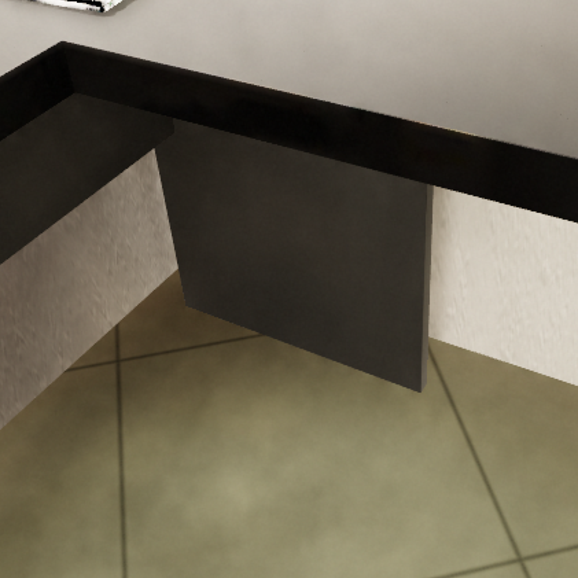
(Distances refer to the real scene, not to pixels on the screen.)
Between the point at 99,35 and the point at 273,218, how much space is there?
0.594m

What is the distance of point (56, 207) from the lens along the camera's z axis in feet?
2.747

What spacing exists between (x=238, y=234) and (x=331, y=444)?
26.1 centimetres

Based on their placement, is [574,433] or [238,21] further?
[574,433]

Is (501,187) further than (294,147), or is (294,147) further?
(294,147)

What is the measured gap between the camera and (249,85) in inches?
12.90

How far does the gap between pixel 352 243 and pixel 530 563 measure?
362mm

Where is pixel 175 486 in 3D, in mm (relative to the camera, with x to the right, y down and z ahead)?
(-120, 208, 934)

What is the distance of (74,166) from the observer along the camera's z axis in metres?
0.841

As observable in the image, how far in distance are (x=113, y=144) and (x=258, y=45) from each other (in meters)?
0.553

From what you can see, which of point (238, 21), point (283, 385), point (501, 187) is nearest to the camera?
point (501, 187)

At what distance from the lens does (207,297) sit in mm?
1114

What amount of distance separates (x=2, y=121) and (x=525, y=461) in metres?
0.720

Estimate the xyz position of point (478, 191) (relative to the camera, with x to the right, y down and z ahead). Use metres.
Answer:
(0.067, -0.034, 0.300)

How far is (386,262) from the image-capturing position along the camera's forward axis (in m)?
0.906

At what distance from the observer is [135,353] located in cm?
109.3

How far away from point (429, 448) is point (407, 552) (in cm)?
13.0

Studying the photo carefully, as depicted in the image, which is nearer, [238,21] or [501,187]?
[501,187]

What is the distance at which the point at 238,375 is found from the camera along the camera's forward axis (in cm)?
105.0

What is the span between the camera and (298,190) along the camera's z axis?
91.2 centimetres

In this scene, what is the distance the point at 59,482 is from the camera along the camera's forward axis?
95.1 centimetres

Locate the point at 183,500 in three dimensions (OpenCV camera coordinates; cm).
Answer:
(-10.9, 22.0, 92.0)

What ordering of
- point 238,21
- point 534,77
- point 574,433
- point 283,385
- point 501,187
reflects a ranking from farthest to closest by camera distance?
point 283,385 → point 574,433 → point 238,21 → point 534,77 → point 501,187
